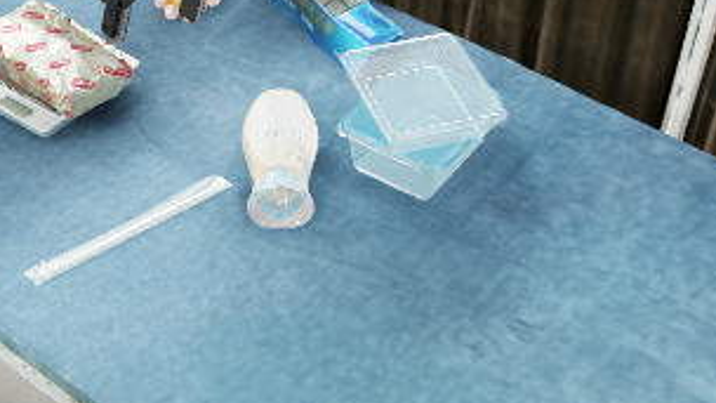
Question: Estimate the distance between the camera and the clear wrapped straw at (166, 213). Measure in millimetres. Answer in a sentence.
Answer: I'd estimate 1188 mm.

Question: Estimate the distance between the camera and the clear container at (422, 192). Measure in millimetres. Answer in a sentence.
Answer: I'd estimate 1217 mm.

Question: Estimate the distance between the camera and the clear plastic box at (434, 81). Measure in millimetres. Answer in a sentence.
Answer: I'd estimate 1218 mm.

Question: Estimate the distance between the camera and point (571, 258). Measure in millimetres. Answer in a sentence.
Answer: I'd estimate 1182 mm.

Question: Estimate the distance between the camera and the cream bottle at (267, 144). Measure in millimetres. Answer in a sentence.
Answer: I'd estimate 1208 mm.

